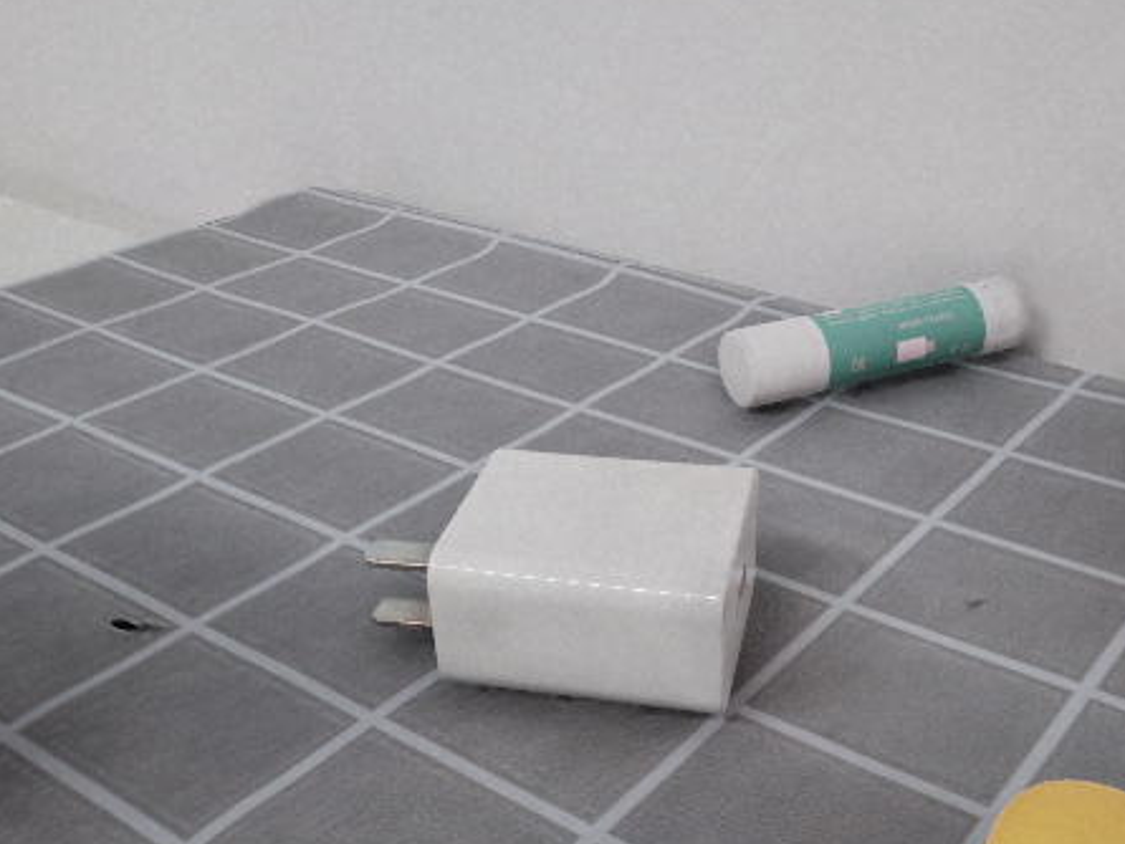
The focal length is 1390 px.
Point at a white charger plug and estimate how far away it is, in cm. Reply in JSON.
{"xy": [605, 549], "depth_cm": 22.8}
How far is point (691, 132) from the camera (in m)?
0.417
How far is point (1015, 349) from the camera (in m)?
0.382
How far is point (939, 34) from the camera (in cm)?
36.0
